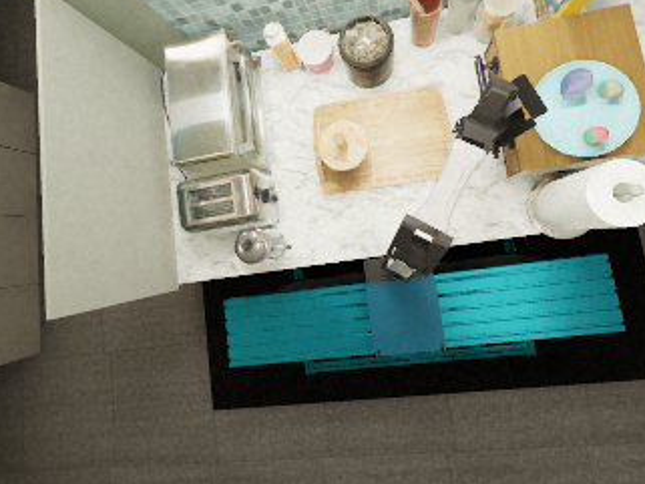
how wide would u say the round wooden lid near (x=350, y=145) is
137mm
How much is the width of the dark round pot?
153mm
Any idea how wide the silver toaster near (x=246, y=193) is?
165mm
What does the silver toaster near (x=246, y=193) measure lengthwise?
284mm
